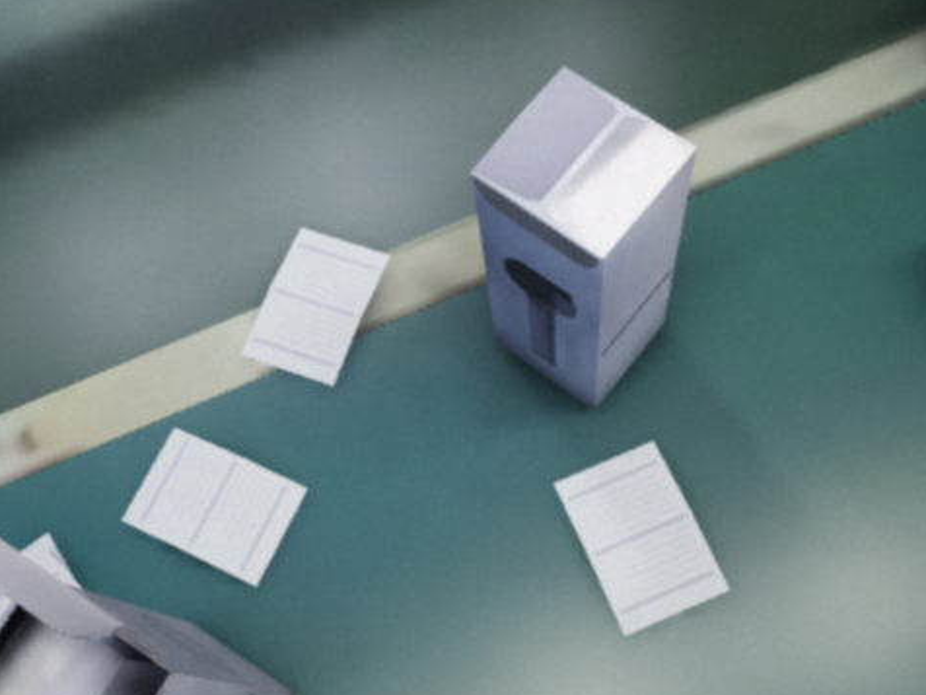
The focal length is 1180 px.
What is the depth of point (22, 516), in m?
0.640
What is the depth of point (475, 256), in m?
0.671
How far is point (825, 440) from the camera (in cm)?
60.8
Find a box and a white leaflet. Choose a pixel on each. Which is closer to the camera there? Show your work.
Box: pixel (580, 242), depth: about 46.4 cm
White leaflet: pixel (191, 495), depth: about 63.0 cm
Depths: 46.4 < 63.0
Closer: box
